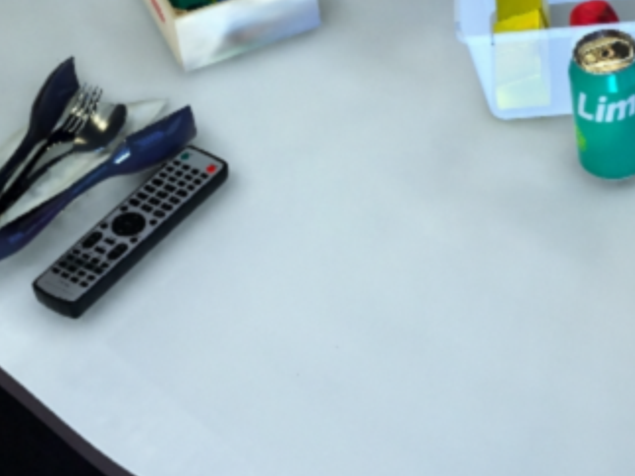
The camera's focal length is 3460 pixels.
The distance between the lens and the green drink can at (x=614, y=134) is 2.8 m.
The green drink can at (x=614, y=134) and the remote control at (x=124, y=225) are 0.4 m apart.
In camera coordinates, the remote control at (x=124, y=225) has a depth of 2.9 m.
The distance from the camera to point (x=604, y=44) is 2.8 m.
